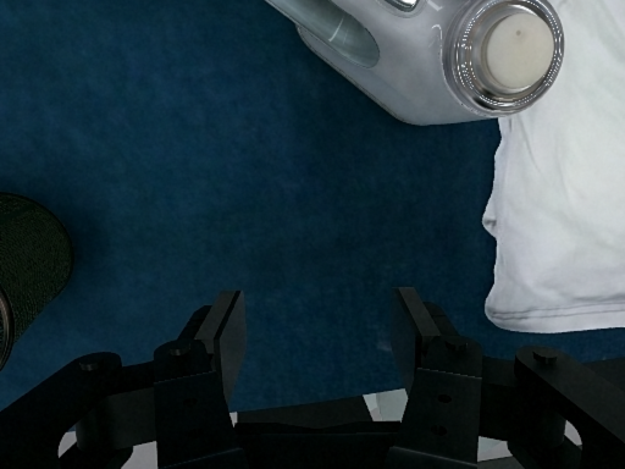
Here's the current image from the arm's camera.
- the spot at (454, 406) distance from lens: 0.082 metres
- Euclidean distance the spot at (530, 275) to the spot at (305, 465): 0.327 metres
- measured depth of the spot at (410, 314): 0.132 metres
- estimated depth of the spot at (90, 397): 0.098 metres
- the spot at (305, 465) depth: 0.077 metres
- Euclidean distance the spot at (410, 314) to the spot at (529, 384): 0.037 metres
- how much farther the spot at (597, 189) is than the spot at (529, 384): 0.246 metres
